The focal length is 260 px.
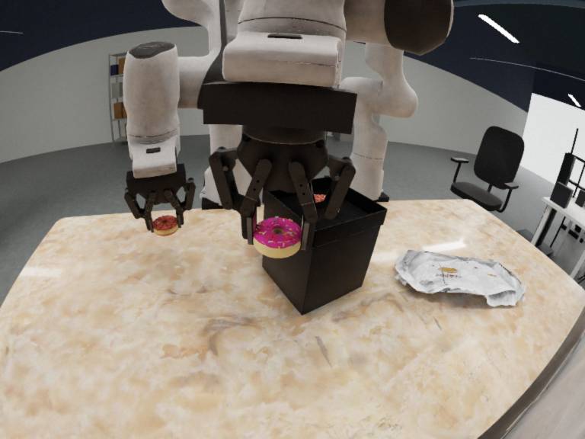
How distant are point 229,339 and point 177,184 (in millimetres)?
248

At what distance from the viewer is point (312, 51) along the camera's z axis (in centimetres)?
11.6

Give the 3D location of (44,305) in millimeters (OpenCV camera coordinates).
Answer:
(-487, 168, 327)

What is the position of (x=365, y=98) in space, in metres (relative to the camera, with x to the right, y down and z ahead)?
(0.216, -0.358, 0.697)

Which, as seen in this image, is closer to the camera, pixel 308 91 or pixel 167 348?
pixel 308 91

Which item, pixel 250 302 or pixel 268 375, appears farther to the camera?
pixel 250 302

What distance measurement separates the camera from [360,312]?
0.43 m

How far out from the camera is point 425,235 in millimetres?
689

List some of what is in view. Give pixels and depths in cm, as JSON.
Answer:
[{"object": "white bag", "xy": [423, 272], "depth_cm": 50.6}, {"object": "black box", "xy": [310, 288], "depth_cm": 39.3}, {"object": "pink mini donut", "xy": [278, 241], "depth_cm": 26.2}, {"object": "orange mini donut", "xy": [165, 222], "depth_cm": 48.8}]

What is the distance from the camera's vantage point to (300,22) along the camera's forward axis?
13.8cm

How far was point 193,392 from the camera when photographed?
27.8 cm

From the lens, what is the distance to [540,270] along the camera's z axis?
55.7 centimetres

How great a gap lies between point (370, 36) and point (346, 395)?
1.412ft

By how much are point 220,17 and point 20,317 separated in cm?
69.4

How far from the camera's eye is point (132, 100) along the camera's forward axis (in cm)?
28.4

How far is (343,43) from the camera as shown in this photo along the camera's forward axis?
16.8cm

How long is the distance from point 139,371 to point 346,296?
37.6 cm

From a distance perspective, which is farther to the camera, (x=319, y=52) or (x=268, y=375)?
(x=268, y=375)
